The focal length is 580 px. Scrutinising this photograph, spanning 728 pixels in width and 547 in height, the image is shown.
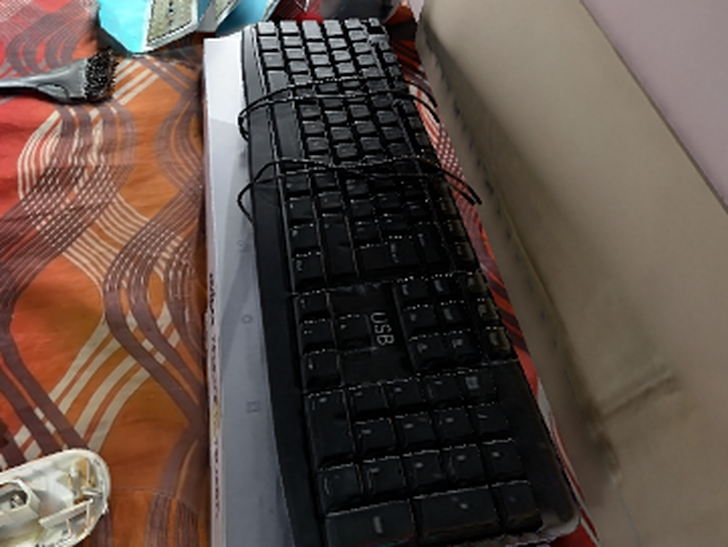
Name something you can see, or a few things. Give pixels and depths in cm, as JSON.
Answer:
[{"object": "white mouse shell", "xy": [33, 505], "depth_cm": 28.7}, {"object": "black keyboard", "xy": [402, 277], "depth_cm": 35.7}]

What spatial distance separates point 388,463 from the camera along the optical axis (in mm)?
279

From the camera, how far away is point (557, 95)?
0.357m

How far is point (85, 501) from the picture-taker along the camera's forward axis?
0.285m

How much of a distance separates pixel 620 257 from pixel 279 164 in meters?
0.233

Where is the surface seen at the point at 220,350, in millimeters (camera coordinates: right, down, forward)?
(-83, 44, 337)

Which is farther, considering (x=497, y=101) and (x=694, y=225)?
(x=497, y=101)

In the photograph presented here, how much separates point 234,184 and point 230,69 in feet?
0.485

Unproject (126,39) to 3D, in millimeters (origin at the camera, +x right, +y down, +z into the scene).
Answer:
(-237, -233, 560)

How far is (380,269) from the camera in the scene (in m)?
0.351

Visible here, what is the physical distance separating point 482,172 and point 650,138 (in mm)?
164

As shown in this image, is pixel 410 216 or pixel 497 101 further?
pixel 497 101

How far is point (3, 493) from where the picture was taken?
0.295m

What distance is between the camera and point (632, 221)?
0.296m

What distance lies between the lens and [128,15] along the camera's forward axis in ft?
1.926

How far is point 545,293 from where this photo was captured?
0.362 metres

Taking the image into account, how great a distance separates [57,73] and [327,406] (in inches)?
16.74

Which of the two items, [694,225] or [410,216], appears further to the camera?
[410,216]
